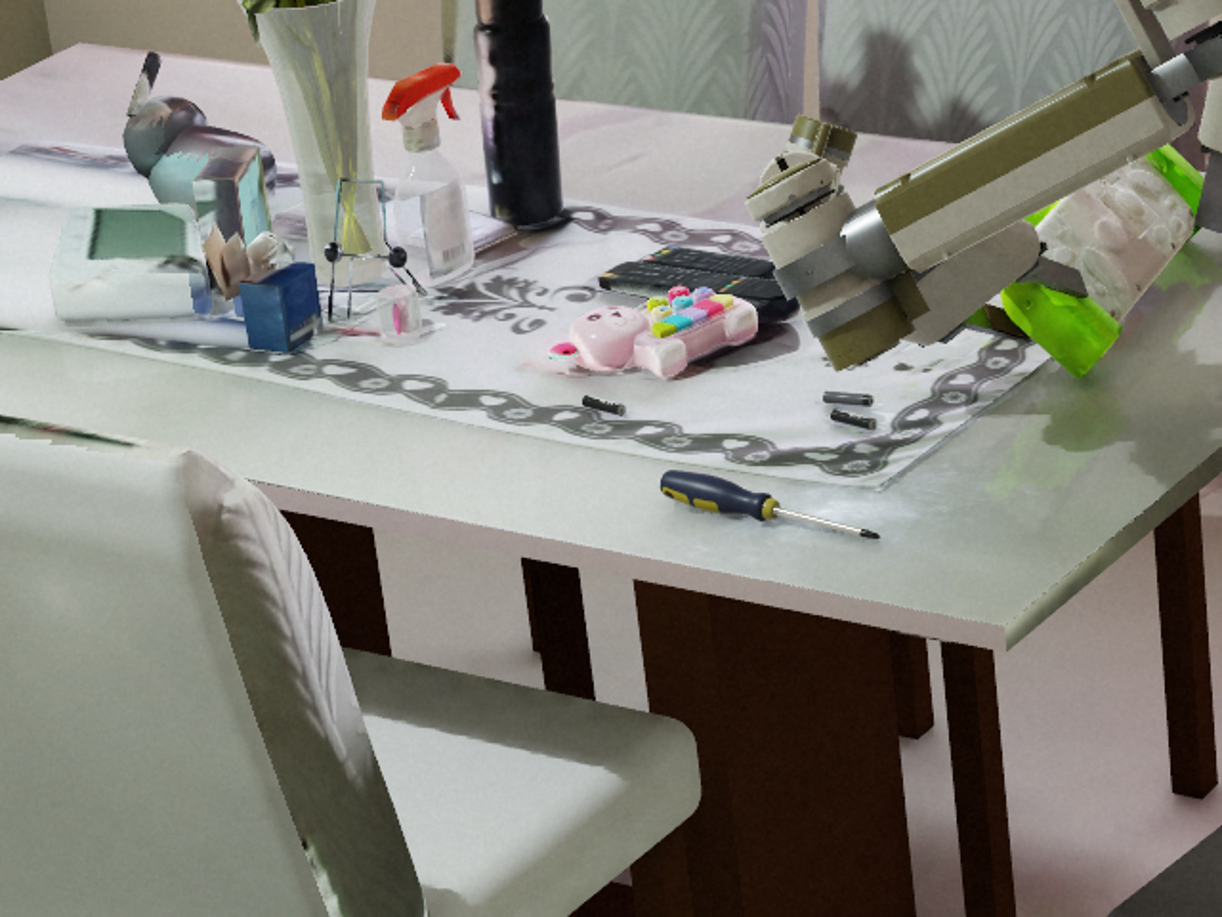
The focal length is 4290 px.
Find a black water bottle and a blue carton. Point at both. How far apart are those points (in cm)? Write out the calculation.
Black water bottle: pixel (527, 182), depth ≈ 407.0 cm
Blue carton: pixel (243, 270), depth ≈ 387.9 cm
Gap in the image plane ≈ 27.0 cm
Depth gap = 407.0 - 387.9 = 19.1 cm
Distance = sqrt(gap in the image plane^2 + depth gap^2) = sqrt(27.0^2 + 19.1^2) = 33.1 cm
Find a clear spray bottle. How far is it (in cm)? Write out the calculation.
Position in the image: (426, 213)
Opposite edges: (419, 101), (439, 282)
Apparent size = sqrt((439 - 419)^2 + (282 - 101)^2) = 182 px
True size ≈ 17.1 cm
Depth = focal length * true size / apparent size = 4290 * 17.1 / 182 = 403.1 cm
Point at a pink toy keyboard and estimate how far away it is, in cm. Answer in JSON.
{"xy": [600, 346], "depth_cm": 371.8}
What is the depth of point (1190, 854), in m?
3.685
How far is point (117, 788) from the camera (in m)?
3.386
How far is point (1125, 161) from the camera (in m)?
2.898
